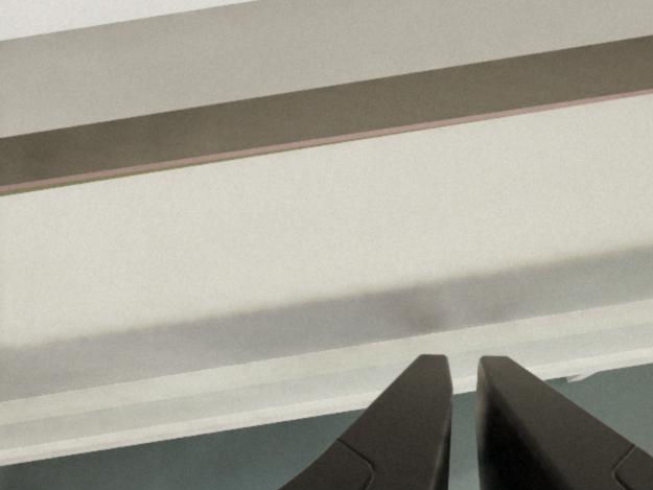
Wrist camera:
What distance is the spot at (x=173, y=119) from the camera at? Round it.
around 16 centimetres
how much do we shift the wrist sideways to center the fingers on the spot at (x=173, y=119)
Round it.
left by 5 centimetres
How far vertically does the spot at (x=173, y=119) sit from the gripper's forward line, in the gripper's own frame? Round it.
up by 3 centimetres
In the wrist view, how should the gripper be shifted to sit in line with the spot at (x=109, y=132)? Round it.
left by 7 centimetres, then up by 3 centimetres
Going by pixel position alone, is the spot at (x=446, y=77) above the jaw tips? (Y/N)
Y
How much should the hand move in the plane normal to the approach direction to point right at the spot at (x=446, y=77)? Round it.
left by 0 centimetres, then up by 4 centimetres
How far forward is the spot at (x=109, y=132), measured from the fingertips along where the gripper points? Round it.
around 6 centimetres
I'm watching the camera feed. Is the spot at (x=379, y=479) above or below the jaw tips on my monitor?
below
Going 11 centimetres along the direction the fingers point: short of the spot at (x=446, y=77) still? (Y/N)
N
